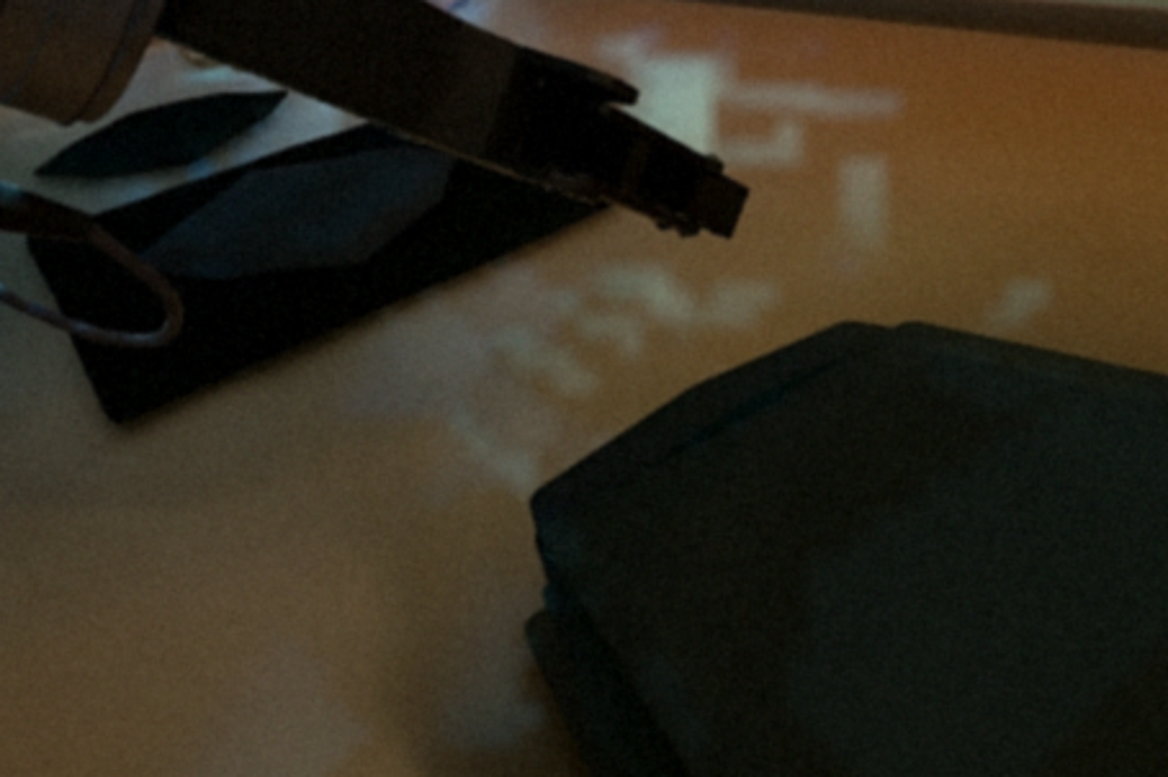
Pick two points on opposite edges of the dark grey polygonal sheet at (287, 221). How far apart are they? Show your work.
Physical size ≈ 18.5 cm
Edges: (149, 245), (444, 194)
Size in pixels = √((444 - 149)² + (245 - 194)²) = 299 px
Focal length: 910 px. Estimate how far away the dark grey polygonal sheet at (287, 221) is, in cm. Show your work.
Distance = focal length · physical size / size in pixels = 910 · 18.5 / 299 = 56.3 cm
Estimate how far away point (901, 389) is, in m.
0.247
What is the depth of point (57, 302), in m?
0.533
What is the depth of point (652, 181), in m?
0.227
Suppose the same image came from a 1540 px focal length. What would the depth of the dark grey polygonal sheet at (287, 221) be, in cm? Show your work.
Distance = focal length · physical size / size in pixels = 1540 · 18.5 / 299 = 95.3 cm
